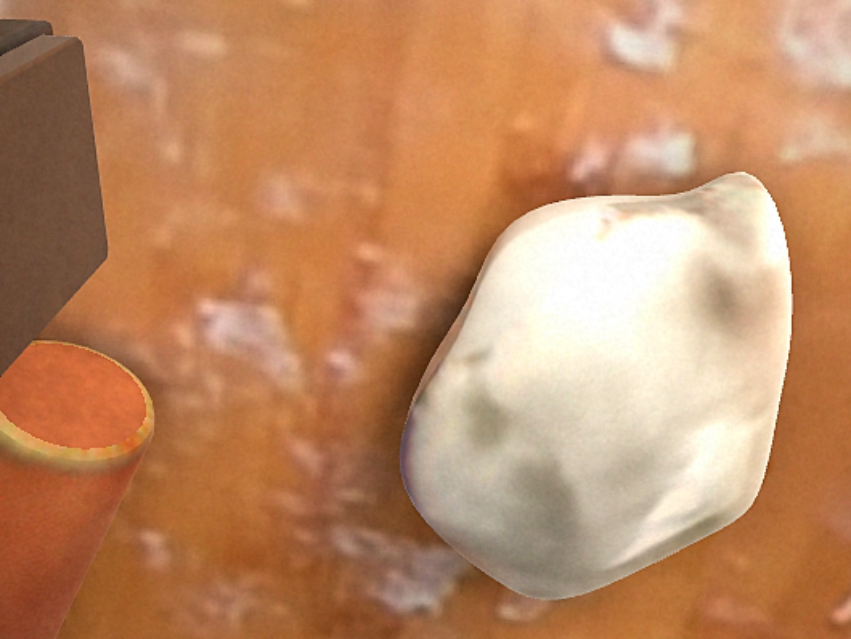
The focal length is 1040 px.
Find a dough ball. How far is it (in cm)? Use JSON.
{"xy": [647, 405], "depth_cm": 15.4}
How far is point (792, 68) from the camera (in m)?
0.165
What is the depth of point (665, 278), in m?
0.157
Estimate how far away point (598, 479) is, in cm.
15.8
